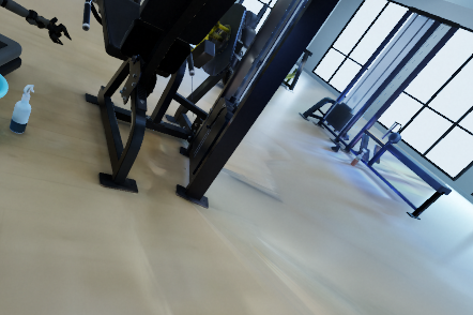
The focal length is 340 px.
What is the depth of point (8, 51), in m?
1.78
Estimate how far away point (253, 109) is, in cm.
162.8
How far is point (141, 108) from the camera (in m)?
1.61
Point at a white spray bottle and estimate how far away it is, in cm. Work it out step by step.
Location: (24, 109)
Edges: (15, 132), (25, 100)
Span in pixels = sqrt((25 - 15)**2 + (132 - 100)**2) = 34 px
Physical span ~ 16.4 cm
Distance = focal length * physical span / span in pixels = 340 * 16.4 / 34 = 164.0 cm
